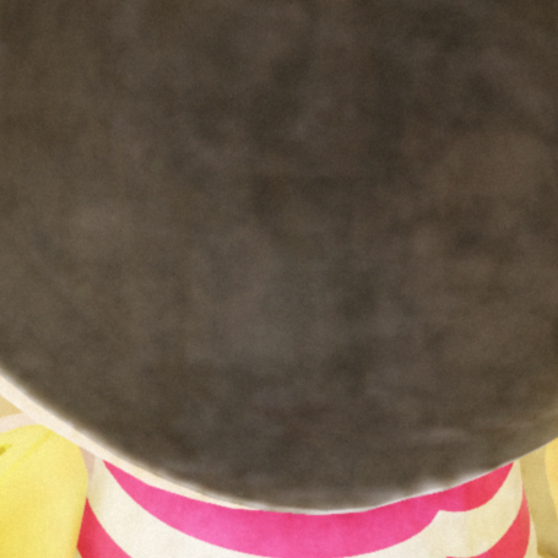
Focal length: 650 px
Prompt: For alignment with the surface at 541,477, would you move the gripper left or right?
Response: right

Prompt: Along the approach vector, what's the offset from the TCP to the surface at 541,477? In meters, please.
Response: 0.052

